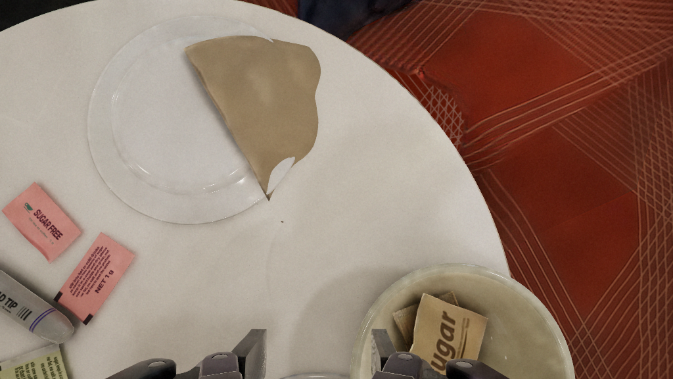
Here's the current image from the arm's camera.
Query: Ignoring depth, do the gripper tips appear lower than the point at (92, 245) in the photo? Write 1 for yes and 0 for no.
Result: 1
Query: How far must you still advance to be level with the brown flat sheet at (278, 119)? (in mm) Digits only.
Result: 84
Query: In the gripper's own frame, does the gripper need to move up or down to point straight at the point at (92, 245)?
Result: up
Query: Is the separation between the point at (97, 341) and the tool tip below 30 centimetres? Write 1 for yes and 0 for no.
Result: 1
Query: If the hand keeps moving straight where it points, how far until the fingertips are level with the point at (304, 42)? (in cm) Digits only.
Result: 9.3
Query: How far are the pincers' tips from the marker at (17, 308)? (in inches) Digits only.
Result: 9.5
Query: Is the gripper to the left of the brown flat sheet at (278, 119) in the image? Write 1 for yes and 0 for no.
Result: 0
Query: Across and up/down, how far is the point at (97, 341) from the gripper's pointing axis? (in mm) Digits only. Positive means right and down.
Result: (-180, 27)
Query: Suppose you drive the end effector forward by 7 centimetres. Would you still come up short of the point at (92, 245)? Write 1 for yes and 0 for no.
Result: 1
